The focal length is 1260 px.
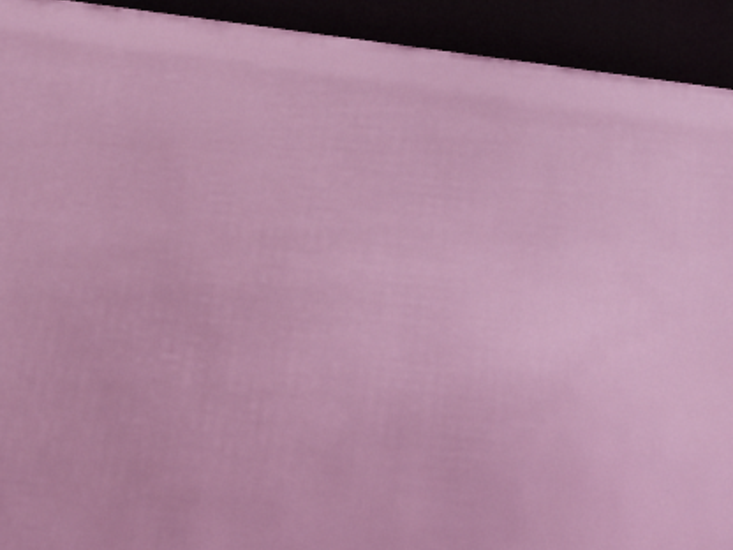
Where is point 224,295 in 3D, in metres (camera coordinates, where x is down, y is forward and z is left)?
(0.003, 0.184, 0.021)

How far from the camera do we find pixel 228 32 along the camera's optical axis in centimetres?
19.4

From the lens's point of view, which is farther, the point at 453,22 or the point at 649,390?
the point at 453,22

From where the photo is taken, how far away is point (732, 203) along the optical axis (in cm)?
18.4

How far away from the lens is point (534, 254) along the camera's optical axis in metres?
0.184

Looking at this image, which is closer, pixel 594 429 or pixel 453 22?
pixel 594 429

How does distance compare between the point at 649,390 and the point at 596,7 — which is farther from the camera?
the point at 596,7

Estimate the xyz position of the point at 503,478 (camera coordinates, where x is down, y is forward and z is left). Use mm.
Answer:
(29, 176, -19)

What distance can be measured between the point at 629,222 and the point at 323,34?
0.057 m

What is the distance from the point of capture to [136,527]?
0.580 feet

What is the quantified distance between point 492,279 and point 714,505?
0.045 meters

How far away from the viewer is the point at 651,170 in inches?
7.33

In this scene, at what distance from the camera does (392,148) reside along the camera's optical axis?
0.189 meters

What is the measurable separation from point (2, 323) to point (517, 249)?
0.075m

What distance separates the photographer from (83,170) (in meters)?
0.190

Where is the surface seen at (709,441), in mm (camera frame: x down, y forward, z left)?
(24, 176, -49)

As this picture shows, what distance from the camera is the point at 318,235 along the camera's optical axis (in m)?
0.186

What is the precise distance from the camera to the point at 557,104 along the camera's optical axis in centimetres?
18.9
